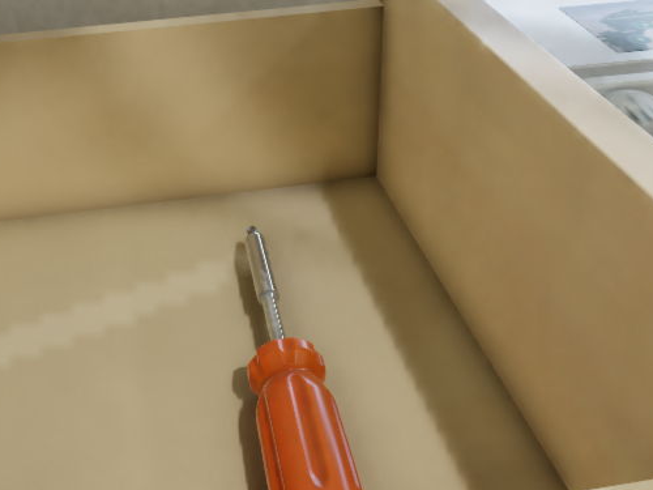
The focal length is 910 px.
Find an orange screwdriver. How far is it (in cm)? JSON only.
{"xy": [286, 405], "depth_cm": 31.5}
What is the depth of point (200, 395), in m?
0.363
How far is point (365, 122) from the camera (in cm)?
48.6
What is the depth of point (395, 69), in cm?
44.8
